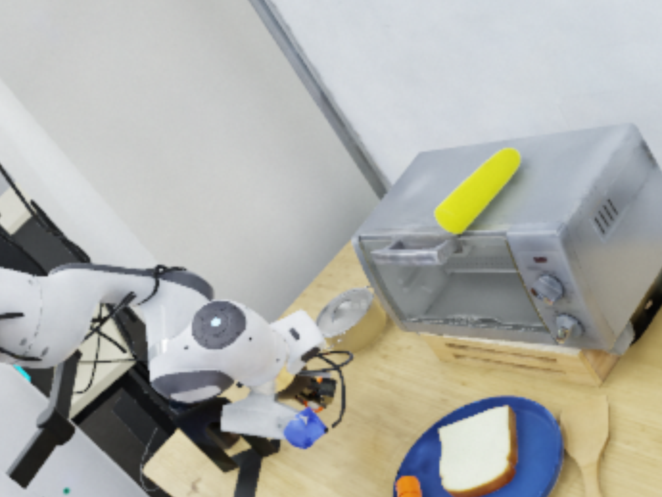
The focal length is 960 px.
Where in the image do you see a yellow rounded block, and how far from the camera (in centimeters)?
[484,179], 128.2 centimeters

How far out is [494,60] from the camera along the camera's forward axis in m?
1.57

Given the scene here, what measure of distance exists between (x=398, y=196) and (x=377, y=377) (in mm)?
314

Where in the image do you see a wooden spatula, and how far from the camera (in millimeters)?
(590, 444), 1211 millimeters

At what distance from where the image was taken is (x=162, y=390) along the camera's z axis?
125.1 centimetres

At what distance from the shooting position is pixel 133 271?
124.5cm

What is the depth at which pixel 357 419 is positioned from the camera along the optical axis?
1533 millimetres

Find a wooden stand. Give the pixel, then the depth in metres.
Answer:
[582, 365], 1.271 metres

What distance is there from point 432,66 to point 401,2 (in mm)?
124

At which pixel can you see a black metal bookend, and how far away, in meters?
[212,413], 1.542 meters

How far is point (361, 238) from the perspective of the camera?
145.3cm

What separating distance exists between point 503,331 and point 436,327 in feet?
0.43

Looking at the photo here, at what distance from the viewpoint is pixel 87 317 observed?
1.13 meters

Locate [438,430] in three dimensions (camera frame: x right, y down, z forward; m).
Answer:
(0.150, 0.265, 1.384)

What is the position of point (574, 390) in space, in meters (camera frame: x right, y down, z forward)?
(0.320, 0.193, 1.311)

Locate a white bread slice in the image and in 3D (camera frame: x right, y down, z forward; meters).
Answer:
(488, 438), at (0.206, 0.257, 1.294)

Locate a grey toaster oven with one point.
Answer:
(540, 240)

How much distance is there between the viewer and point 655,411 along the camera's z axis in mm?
1206

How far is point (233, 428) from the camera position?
1333 millimetres

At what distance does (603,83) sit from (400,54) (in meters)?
0.40
